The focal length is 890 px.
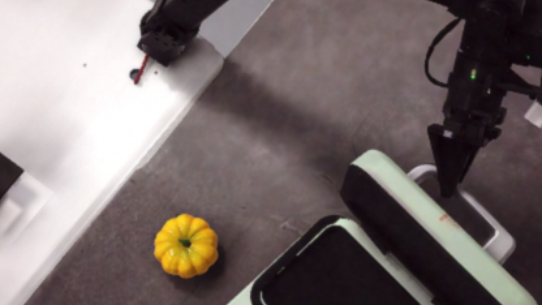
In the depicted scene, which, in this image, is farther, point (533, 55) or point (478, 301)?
point (478, 301)

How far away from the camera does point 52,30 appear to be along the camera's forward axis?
1.278 meters

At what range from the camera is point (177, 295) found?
3.829 feet

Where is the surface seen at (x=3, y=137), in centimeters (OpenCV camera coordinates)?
(-37.0, -2.1, 122.4)

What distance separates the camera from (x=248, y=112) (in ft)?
4.125

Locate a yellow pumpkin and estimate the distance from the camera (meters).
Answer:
(184,236), 1.139 meters

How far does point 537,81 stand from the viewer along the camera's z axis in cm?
128.9

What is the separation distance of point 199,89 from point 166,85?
4.8 cm

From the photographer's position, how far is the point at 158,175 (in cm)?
122.2

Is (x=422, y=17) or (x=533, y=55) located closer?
(x=533, y=55)

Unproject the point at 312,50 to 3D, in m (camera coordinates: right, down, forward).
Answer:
(0.059, -0.148, 1.294)

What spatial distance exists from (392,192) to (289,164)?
0.294m

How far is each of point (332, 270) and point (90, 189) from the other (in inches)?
13.65

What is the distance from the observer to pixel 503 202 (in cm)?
122.5

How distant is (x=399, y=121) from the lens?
1.260 metres

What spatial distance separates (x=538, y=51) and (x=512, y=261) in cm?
38.7

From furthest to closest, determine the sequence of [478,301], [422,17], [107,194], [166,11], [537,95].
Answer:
[422,17] → [107,194] → [166,11] → [478,301] → [537,95]

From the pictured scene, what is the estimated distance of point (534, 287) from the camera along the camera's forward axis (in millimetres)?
1187
